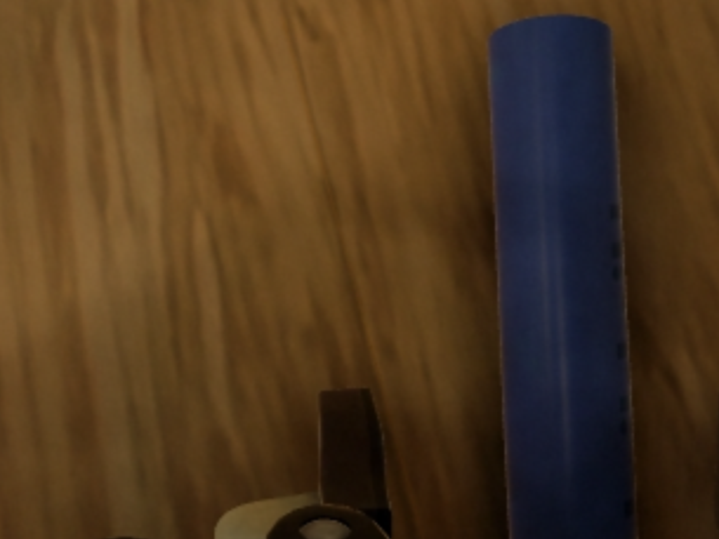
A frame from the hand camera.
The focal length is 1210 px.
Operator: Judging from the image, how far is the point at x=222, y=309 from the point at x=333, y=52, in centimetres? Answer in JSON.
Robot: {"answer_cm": 4.5}
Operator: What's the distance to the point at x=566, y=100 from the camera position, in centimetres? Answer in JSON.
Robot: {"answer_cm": 17.4}
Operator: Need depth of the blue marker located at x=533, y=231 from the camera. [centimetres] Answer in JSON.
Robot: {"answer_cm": 17.2}
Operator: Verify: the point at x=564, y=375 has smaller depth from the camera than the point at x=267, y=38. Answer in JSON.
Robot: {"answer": true}
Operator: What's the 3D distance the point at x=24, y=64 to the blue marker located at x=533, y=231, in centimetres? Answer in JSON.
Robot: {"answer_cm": 8.4}
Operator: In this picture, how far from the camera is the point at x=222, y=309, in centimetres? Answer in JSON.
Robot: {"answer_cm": 18.6}
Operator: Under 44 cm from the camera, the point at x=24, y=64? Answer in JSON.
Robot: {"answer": true}
